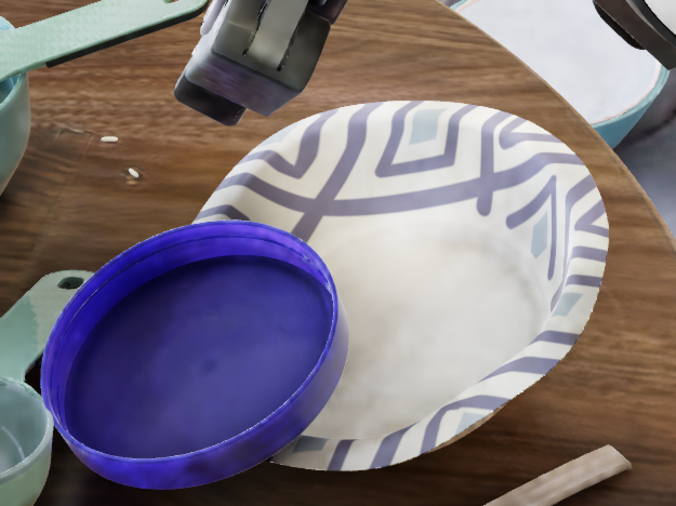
Edge to edge, the blue lid spans 95 millimeters.
